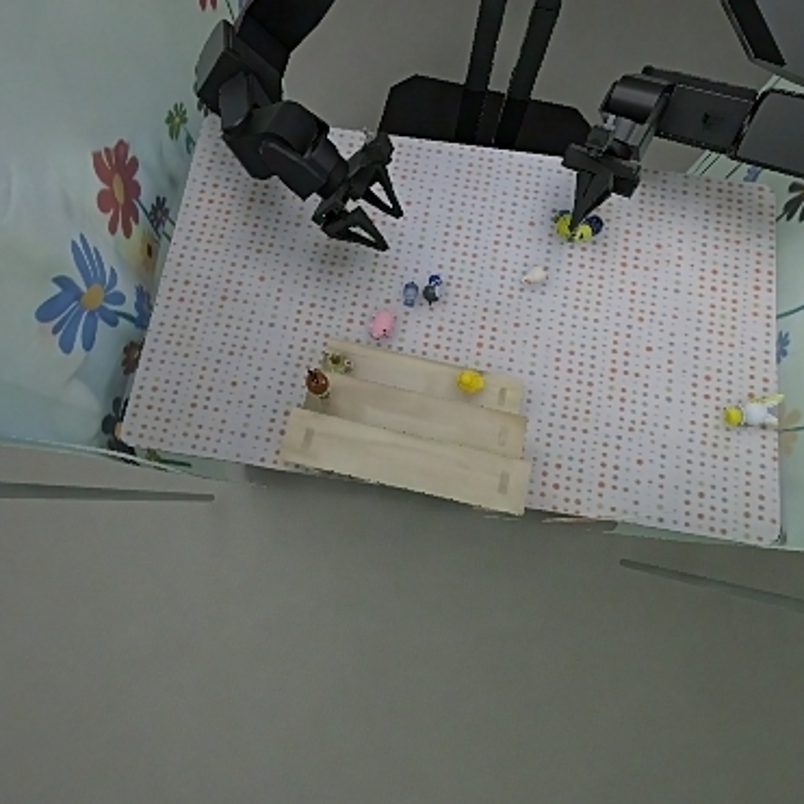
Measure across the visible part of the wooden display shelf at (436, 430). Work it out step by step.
Real size ~ 29.9 cm
Edge pixels: (303, 401), (521, 449)
Size in the image = sqrt((521 - 303)**2 + (449 - 401)**2) = 223 px
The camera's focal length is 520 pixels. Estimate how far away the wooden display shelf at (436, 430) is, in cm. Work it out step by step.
Depth = focal length * real size / size in the image = 520 * 29.9 / 223 = 69.7 cm
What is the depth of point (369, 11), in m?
1.881
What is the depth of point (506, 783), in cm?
135.0
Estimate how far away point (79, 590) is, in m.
1.460
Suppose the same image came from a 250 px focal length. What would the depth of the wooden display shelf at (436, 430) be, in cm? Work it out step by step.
Depth = focal length * real size / size in the image = 250 * 29.9 / 223 = 33.5 cm
